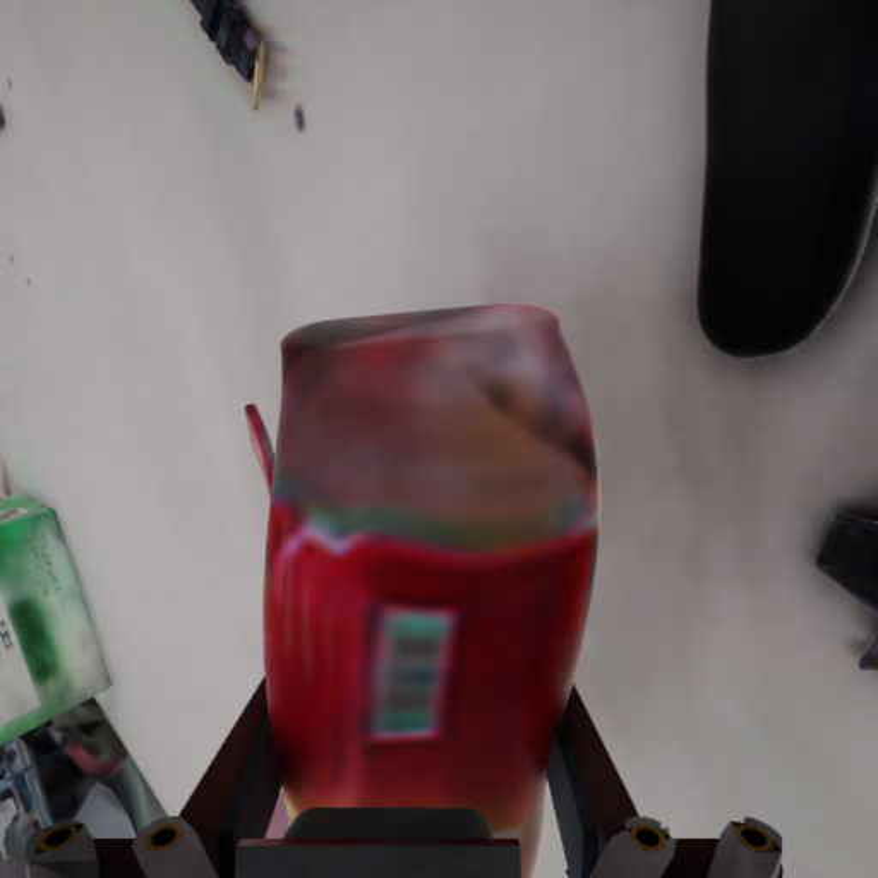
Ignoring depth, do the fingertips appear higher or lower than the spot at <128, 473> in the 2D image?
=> lower
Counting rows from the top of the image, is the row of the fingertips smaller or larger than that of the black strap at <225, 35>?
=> larger
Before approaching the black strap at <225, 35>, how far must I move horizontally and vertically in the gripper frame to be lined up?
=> 9.6 cm to the left, 23.5 cm up
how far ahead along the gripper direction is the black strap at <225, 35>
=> 17.2 cm
